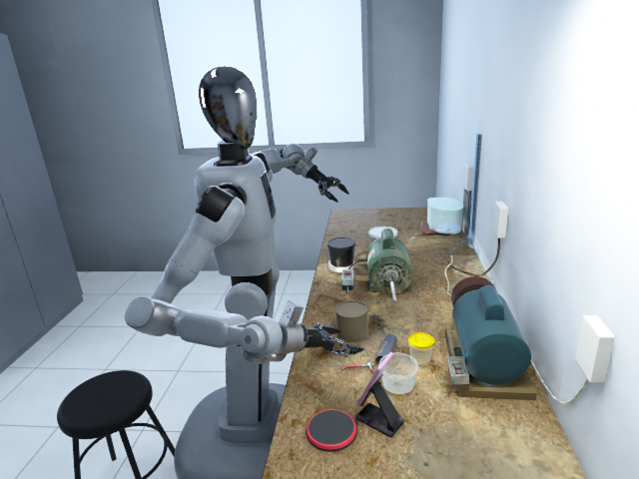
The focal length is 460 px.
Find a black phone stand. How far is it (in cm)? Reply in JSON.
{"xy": [387, 415], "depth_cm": 114.3}
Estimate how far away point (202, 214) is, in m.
1.27
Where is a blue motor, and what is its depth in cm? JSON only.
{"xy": [472, 313], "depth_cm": 129.0}
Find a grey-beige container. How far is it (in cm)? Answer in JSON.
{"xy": [351, 332], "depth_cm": 149.5}
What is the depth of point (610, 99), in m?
0.87
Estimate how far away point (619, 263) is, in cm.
85.0
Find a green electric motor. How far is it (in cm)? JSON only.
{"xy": [379, 267], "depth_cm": 172.8}
